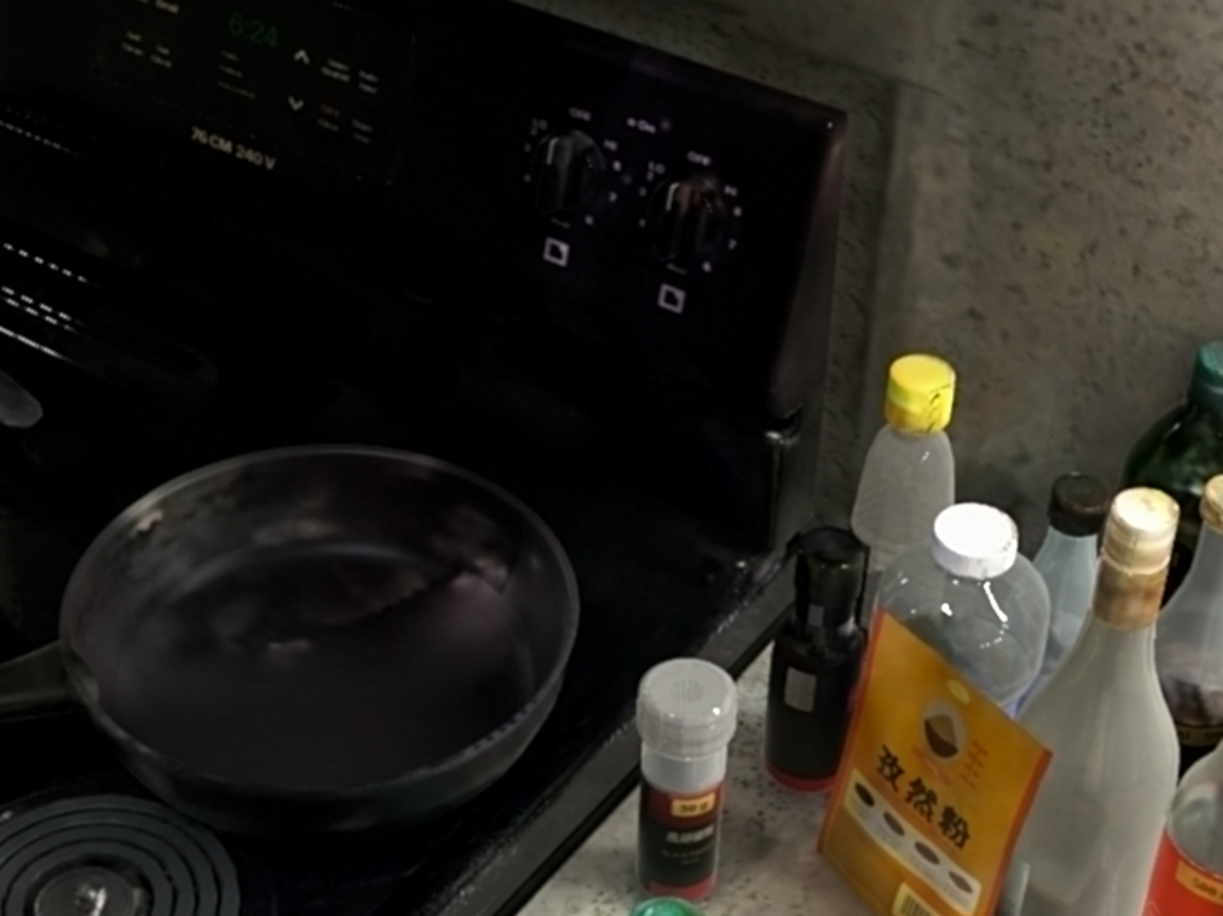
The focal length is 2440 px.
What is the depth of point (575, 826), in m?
1.31
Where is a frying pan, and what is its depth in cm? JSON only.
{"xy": [323, 682], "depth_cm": 132.7}
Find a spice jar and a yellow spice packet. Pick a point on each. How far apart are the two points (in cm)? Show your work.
Spice jar: pixel (665, 786), depth ≈ 122.8 cm
Yellow spice packet: pixel (911, 826), depth ≈ 122.9 cm
Difference across the image ≈ 12.6 cm
Depth difference = 122.9 − 122.8 = 0.1 cm
Total distance = √(difference across the image² + depth difference²) = √(12.6² + 0.1²) = 12.6 cm
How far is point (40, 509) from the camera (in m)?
1.47
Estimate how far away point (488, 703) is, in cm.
131.2
